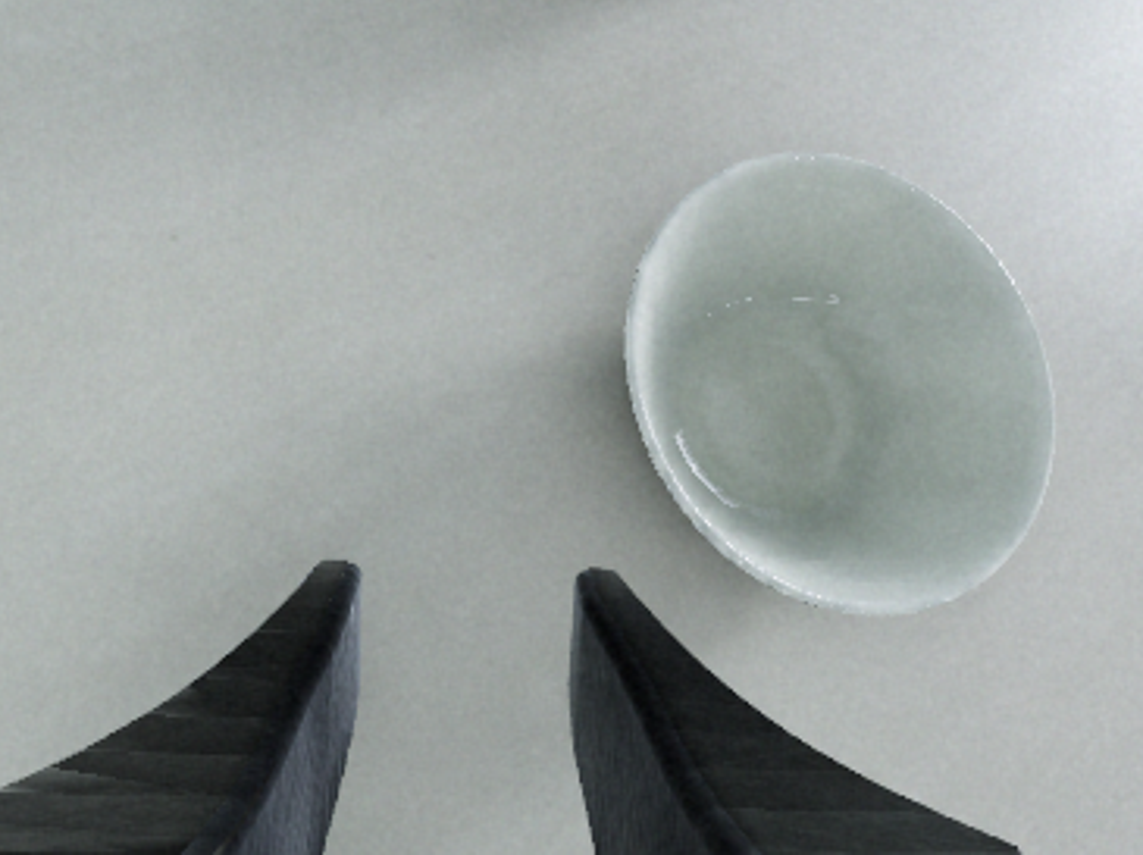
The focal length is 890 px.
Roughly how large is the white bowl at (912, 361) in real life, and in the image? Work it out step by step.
True size ~ 13.2 cm
Edge pixels: (731, 166), (948, 600)
Size in pixels = sqrt((948 - 731)**2 + (600 - 166)**2) = 485 px
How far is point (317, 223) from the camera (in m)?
0.272
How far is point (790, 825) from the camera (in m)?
0.067
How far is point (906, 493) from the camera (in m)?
0.277
